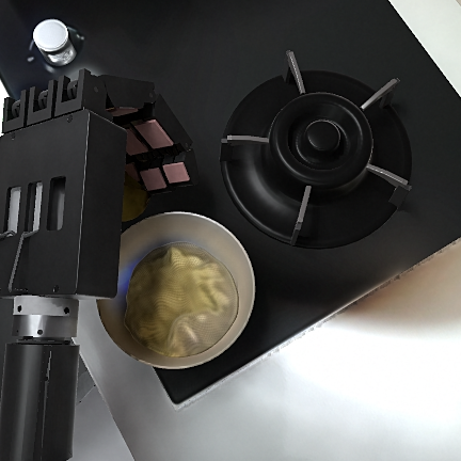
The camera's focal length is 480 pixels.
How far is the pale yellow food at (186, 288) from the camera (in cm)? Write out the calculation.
True span ≈ 11.2 cm
Endpoints: (155, 352), (206, 250)
Apparent span = sqrt((206 - 155)^2 + (352 - 250)^2) = 114 px
Distance = focal length * true span / apparent span = 480 * 11.2 / 114 = 47.2 cm
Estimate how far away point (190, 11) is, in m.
0.57
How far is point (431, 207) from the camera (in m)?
0.52
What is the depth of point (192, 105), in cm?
54.3
